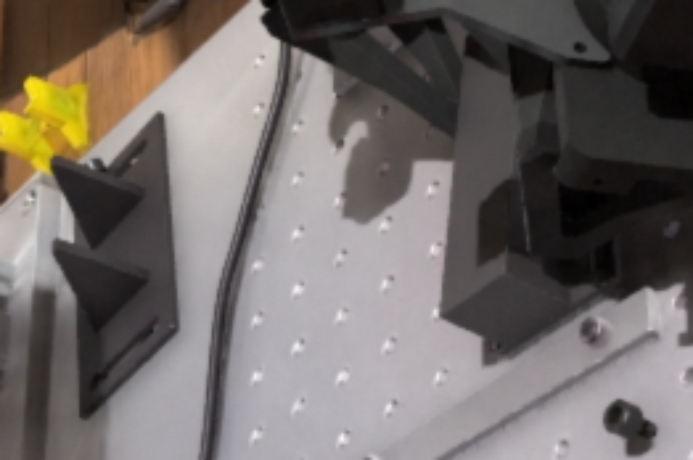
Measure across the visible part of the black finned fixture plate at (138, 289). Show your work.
True span ≈ 4.6 cm
Edge pixels: (61, 269), (174, 262)
Span in the image = √((174 − 61)² + (269 − 262)²) = 113 px
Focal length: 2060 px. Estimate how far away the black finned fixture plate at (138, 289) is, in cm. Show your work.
Distance from the camera = focal length × true span ÷ span in the image = 2060 × 4.6 ÷ 113 = 83.9 cm
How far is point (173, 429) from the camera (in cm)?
80.9
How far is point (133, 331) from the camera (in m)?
0.852
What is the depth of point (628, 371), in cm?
59.5
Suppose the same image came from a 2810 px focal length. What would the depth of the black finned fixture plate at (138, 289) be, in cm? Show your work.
Distance from the camera = focal length × true span ÷ span in the image = 2810 × 4.6 ÷ 113 = 114.4 cm
